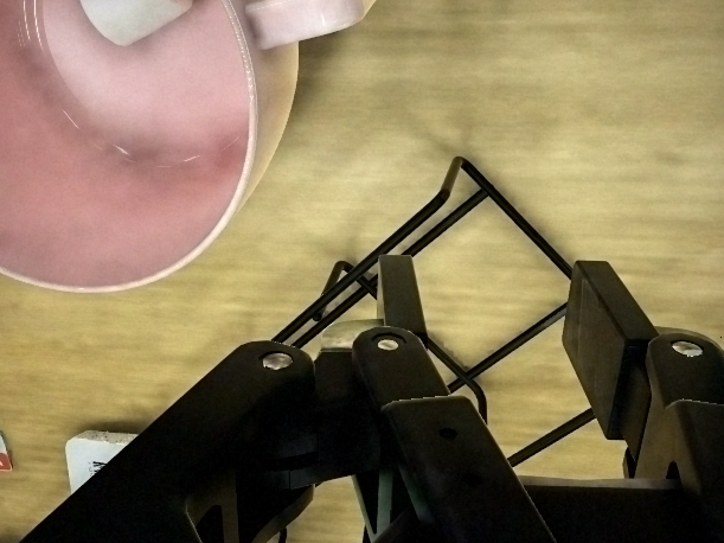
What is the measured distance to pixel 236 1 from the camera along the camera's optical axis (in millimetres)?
190

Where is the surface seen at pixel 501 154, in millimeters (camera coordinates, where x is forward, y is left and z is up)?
(286, -53, 44)

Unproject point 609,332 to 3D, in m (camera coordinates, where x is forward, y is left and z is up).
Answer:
(0.141, -0.046, -0.011)

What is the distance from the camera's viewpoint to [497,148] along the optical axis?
28.5cm

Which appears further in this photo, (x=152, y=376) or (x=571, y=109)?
(x=152, y=376)

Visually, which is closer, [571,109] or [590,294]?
[590,294]

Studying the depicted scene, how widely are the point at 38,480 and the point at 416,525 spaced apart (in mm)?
378

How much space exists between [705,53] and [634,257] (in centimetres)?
7.9

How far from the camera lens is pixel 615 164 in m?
0.281

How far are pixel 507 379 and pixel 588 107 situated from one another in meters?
0.123

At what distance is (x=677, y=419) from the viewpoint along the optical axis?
0.334 feet

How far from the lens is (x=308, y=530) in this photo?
39.6cm

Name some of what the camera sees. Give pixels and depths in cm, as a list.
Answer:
- black wire holder (398,235): 25.0 cm

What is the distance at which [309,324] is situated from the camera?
33.5cm

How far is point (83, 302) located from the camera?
34.9 centimetres

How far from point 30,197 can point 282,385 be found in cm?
19.4

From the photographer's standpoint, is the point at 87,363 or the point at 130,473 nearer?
the point at 130,473

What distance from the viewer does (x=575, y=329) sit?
6.43 inches
